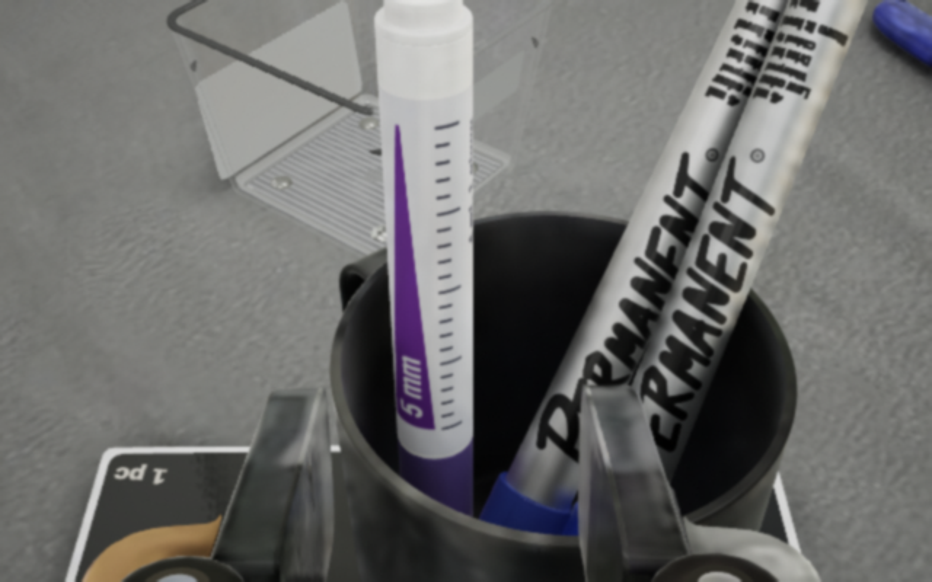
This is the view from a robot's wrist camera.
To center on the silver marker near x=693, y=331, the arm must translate right.
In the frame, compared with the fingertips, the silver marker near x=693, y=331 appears higher.
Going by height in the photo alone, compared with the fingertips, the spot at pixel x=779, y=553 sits lower.
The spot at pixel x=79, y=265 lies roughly 29.6cm from the fingertips.
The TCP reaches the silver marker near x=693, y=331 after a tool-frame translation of 4.3cm to the right, 1.0cm down and 6.4cm forward.
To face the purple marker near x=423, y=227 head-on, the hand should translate 0.6cm to the left and 1.2cm up.
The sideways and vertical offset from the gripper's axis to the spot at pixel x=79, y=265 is 13.7cm to the left and 6.7cm down.
